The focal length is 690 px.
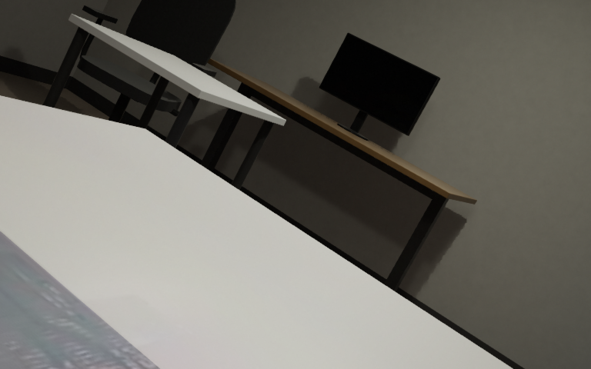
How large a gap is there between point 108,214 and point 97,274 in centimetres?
13.5

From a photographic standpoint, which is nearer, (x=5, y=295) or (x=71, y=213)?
(x=5, y=295)

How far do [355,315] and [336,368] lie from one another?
0.158 metres

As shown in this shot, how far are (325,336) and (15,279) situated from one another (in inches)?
10.70

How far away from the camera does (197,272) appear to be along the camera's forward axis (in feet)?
1.895

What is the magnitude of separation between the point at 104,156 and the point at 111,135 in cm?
12.2

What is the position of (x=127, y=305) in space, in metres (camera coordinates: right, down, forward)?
(-0.111, 0.080, 0.454)

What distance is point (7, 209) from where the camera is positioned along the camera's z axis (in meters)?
0.504

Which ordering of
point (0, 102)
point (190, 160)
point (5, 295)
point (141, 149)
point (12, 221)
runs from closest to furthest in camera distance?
1. point (5, 295)
2. point (12, 221)
3. point (0, 102)
4. point (141, 149)
5. point (190, 160)

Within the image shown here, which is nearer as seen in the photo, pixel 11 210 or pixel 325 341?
pixel 11 210

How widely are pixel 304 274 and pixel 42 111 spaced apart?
0.374m

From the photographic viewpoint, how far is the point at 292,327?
1.868ft

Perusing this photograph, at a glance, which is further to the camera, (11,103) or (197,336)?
(11,103)

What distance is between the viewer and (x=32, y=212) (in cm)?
52.2

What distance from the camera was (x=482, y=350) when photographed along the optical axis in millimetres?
805

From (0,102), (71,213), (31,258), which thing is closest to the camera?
(31,258)

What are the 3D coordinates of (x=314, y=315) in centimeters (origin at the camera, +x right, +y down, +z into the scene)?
(1.7, 11.9, 62.4)

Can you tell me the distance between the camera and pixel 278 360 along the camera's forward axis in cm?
49.3

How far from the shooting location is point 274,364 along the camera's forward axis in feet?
1.582

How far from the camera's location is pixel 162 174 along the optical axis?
2.742 ft

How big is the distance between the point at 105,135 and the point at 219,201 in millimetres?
170

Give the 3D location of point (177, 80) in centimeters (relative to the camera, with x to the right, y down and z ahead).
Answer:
(-35.0, -30.9, 204.3)

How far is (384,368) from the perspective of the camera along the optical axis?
586mm
